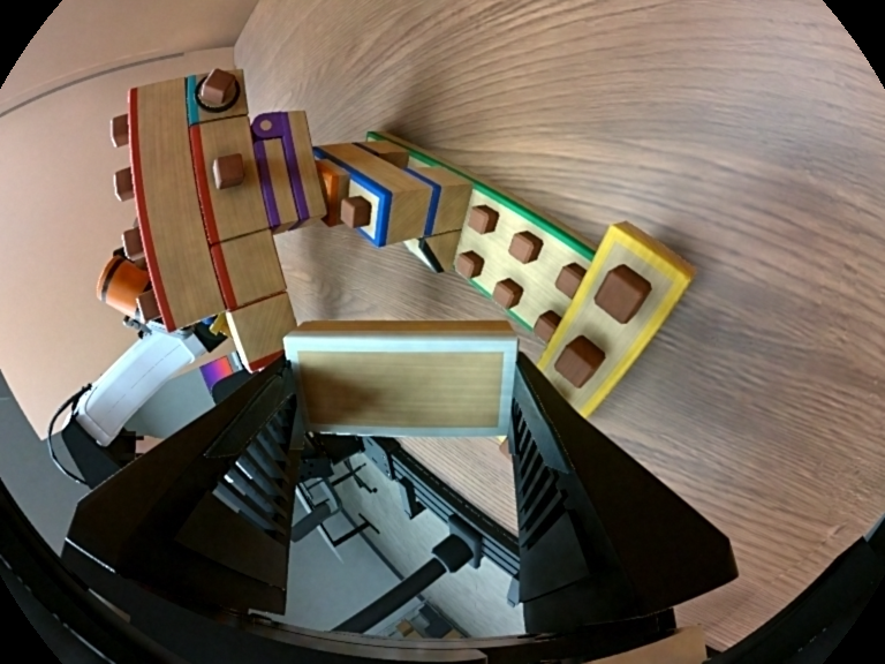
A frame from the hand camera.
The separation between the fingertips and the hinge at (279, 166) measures 12.6 centimeters.
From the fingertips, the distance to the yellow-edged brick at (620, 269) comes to 7.2 centimeters.
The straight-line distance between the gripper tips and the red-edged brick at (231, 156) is 12.5 centimeters.
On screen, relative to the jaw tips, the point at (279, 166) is higher.
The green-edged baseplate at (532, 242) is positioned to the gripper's right.
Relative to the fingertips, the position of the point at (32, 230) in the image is higher.
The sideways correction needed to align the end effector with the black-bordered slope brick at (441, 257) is 1.1 centimeters to the right.
